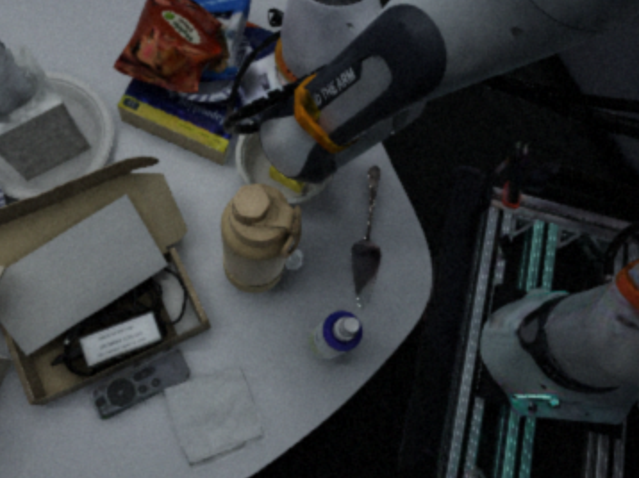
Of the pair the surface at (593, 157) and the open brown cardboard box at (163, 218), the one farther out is the surface at (593, 157).
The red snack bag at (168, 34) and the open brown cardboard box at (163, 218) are 26.5 centimetres apart.
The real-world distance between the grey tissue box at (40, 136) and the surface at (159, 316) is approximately 31.2 centimetres.
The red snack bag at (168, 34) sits 73.1 centimetres from the camera.
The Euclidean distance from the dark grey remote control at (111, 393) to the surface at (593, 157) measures 178.7 centimetres.
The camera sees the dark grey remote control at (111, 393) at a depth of 69.5 centimetres.
